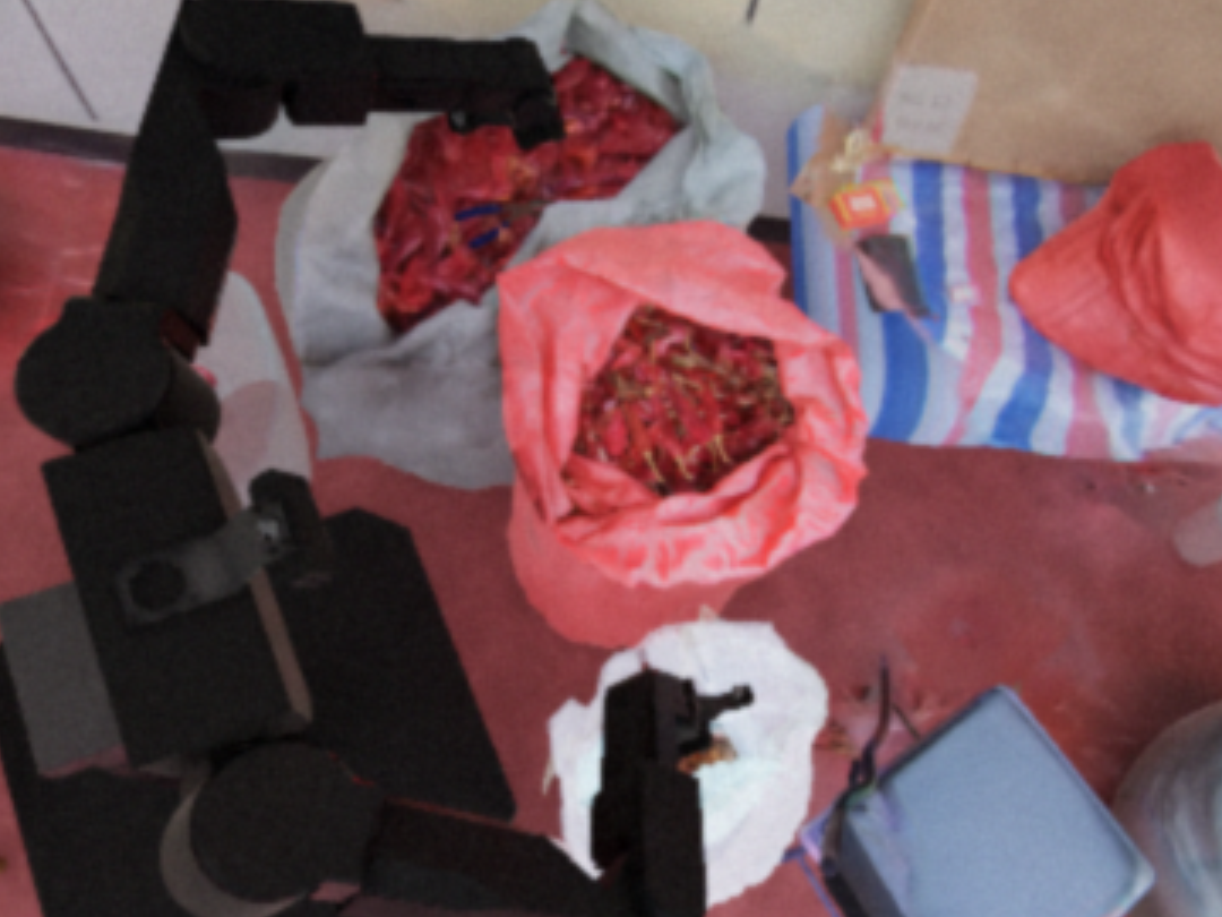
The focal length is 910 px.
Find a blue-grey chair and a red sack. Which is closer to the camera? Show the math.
Blue-grey chair: at (969, 864), depth ≈ 131.1 cm
Red sack: at (707, 297), depth ≈ 118.2 cm
Depths: 118.2 < 131.1
Closer to the camera: red sack
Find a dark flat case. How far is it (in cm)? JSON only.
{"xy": [877, 259], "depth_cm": 159.7}
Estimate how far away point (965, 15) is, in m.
1.369
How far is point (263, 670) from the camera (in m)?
0.706
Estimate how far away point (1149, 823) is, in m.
1.634
